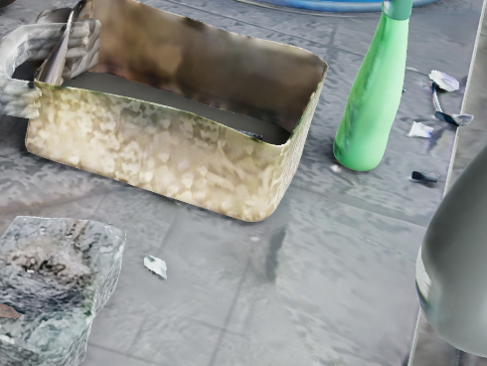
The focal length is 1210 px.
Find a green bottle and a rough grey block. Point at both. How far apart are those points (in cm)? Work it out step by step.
Green bottle: pixel (364, 119), depth ≈ 128.8 cm
Rough grey block: pixel (47, 280), depth ≈ 105.2 cm
Gap across the image ≈ 32.8 cm
Depth gap = 128.8 − 105.2 = 23.6 cm
Distance = √(gap across the image² + depth gap²) = √(32.8² + 23.6²) = 40.4 cm
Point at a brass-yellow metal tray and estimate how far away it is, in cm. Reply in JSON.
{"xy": [116, 123], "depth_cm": 121.4}
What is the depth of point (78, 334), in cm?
101.1
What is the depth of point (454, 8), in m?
1.66
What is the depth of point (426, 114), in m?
1.45
